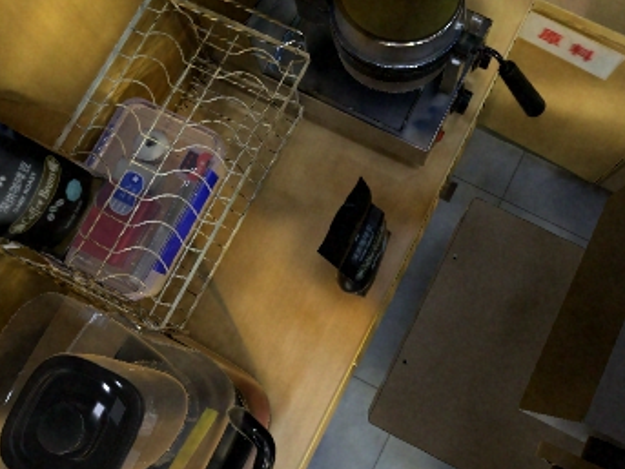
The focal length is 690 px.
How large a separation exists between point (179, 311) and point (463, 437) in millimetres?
664

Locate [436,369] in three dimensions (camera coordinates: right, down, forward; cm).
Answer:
(26.2, 28.5, 144.1)

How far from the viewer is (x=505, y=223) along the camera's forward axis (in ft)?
4.89

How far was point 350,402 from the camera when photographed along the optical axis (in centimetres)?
176.4

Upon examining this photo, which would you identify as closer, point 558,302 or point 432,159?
point 432,159

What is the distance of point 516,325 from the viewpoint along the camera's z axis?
4.743 feet

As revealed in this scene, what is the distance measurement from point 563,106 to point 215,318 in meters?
0.91

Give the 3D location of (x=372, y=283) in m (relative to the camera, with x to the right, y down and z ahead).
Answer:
(0.096, 0.078, 1.085)

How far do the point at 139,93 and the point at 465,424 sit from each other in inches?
35.92

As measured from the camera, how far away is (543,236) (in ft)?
4.85

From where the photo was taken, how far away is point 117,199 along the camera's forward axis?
0.96 metres

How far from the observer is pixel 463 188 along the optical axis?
1852 mm

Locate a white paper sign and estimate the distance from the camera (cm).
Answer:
(578, 53), 128.0 cm

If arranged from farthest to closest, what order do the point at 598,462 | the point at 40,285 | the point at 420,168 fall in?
1. the point at 420,168
2. the point at 40,285
3. the point at 598,462

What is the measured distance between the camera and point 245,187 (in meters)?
1.17

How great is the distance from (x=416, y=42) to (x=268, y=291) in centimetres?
47.2

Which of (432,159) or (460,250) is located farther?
(460,250)

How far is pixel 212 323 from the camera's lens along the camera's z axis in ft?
3.69

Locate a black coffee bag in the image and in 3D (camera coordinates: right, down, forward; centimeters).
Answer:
(42,216), at (-30.1, -2.1, 79.5)
